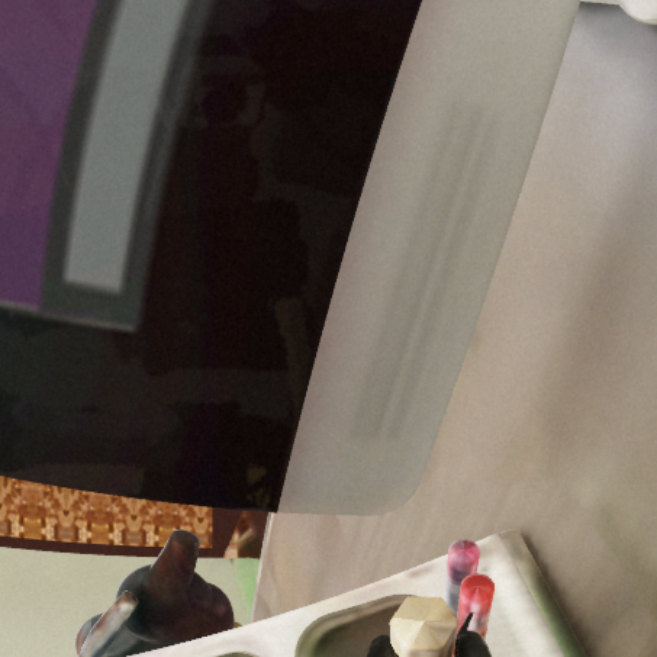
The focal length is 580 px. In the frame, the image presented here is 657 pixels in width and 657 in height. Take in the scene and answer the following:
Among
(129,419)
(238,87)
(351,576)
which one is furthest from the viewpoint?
(351,576)

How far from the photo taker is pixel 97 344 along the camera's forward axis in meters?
0.125

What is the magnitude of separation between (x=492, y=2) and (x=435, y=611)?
0.410ft

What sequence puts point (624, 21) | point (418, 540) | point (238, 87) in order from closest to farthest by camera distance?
point (238, 87) < point (624, 21) < point (418, 540)

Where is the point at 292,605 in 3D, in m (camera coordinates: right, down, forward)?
(-0.035, 0.221, 0.430)

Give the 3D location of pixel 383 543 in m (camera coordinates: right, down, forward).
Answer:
(0.028, 0.121, 0.309)

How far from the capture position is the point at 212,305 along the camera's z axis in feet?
0.418

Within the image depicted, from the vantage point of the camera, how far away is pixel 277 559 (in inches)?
18.43

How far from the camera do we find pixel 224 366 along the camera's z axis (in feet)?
0.439

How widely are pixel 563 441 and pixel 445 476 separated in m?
0.078

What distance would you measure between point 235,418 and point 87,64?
8.7 cm

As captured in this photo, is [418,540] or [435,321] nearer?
[435,321]

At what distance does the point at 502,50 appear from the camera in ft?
0.391

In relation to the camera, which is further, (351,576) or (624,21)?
(351,576)

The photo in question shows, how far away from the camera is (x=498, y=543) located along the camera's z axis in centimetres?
20.2

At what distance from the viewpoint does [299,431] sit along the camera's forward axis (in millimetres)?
148

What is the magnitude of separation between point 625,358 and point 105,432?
0.160 meters

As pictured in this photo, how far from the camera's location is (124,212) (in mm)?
116

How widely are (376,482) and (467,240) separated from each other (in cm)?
7.2

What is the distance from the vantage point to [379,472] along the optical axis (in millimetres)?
158

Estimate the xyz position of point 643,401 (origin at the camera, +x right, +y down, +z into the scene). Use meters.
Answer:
(0.100, 0.024, 0.166)

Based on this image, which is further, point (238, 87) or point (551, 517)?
point (551, 517)

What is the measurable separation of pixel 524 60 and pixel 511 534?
0.167m
